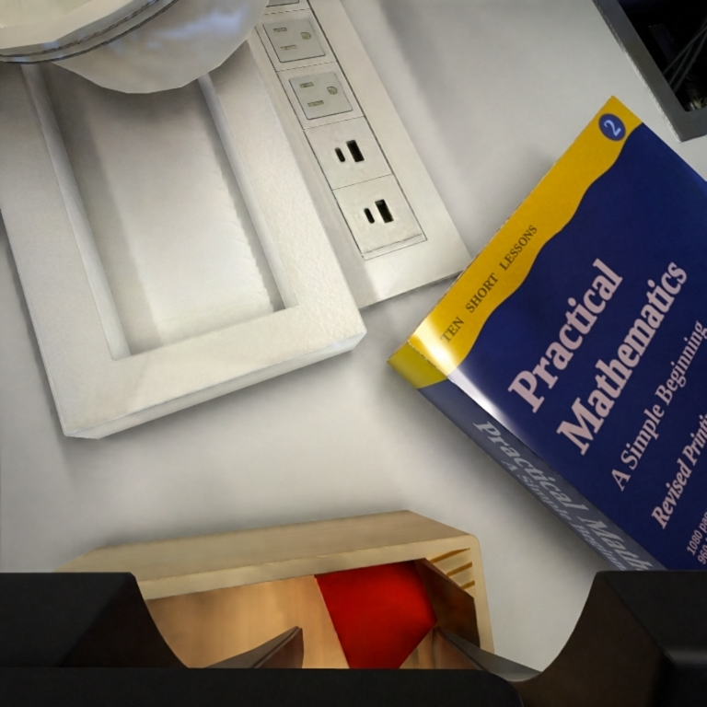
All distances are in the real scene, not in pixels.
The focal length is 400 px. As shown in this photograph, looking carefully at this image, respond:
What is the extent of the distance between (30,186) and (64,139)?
4.2 centimetres

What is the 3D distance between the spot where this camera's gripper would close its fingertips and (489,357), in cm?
11.1

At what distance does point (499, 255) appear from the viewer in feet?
0.579

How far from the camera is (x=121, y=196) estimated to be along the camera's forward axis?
0.180m

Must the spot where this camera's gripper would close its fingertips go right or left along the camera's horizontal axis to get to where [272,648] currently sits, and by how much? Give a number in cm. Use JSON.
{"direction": "left", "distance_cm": 2.5}

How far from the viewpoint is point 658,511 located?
16.5 cm

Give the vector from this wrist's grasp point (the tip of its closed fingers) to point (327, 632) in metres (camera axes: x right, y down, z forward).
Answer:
(-0.015, 0.017, 0.028)

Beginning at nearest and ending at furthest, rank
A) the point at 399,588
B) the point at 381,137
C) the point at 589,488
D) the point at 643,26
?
the point at 399,588 → the point at 589,488 → the point at 381,137 → the point at 643,26

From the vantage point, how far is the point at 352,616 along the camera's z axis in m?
0.131

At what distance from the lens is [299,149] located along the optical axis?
0.212 metres

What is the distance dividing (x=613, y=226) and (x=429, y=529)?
16.6cm

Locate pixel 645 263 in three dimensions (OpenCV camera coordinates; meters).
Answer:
(0.139, -0.043, 0.192)

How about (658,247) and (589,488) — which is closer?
(589,488)

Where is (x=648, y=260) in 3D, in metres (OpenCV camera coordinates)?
(0.141, -0.044, 0.193)

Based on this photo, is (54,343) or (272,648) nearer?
(272,648)

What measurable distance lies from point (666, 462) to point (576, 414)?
0.045 meters

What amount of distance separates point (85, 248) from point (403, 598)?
6.94 inches

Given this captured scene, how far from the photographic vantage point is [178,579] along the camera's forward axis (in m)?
0.107

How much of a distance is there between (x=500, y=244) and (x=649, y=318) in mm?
78

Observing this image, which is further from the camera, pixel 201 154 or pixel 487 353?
pixel 201 154

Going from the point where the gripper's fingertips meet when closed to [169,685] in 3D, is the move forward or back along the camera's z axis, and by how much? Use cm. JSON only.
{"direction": "back", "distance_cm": 10.3}

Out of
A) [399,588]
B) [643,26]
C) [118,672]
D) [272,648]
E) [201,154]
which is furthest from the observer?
[643,26]

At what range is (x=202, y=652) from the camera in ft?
0.502

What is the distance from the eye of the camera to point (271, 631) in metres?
0.159

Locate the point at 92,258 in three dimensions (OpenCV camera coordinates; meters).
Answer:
(-0.106, -0.039, 0.164)

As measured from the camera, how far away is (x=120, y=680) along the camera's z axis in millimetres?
33

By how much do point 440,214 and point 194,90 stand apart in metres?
0.139
